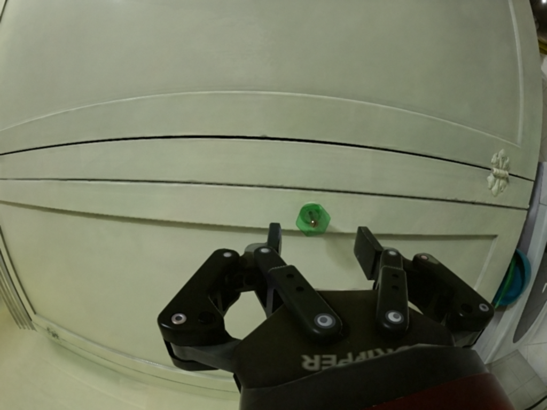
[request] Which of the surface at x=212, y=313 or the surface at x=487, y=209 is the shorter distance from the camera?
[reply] the surface at x=212, y=313
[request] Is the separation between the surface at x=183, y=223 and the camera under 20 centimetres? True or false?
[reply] false
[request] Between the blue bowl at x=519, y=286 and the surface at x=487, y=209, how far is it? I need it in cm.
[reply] approximately 25.3 centimetres
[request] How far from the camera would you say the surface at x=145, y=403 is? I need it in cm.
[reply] approximately 31.9 centimetres
